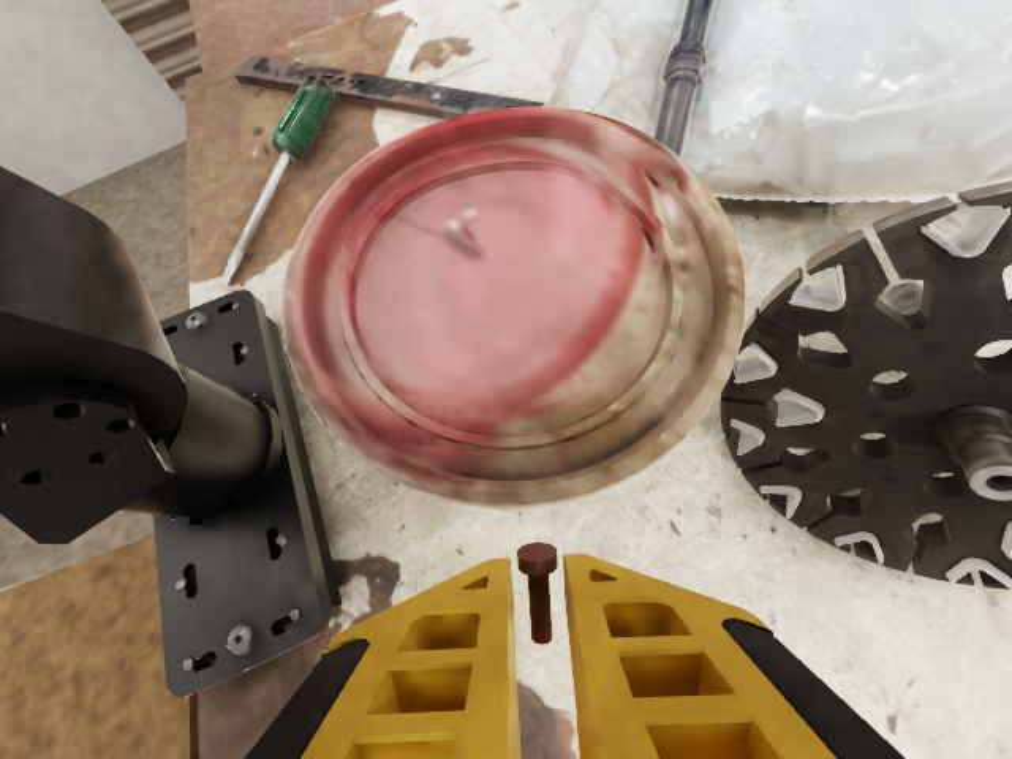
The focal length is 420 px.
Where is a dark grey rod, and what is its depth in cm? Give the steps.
Position in the image: (691, 68)
Opposite edges: (664, 69), (701, 80)
Apparent span = √((701 − 664)² + (80 − 69)²) = 39 px
Physical span ≈ 2.3 cm
Distance = focal length × physical span ÷ apparent span = 420 × 2.3 ÷ 39 = 24.8 cm
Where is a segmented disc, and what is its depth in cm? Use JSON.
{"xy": [824, 391], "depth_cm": 16.3}
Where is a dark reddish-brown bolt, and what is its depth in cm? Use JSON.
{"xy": [536, 571], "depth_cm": 8.2}
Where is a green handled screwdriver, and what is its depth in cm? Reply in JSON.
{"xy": [317, 101], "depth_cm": 33.7}
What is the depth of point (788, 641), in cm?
18.8
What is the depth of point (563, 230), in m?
0.155
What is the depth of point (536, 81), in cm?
35.1
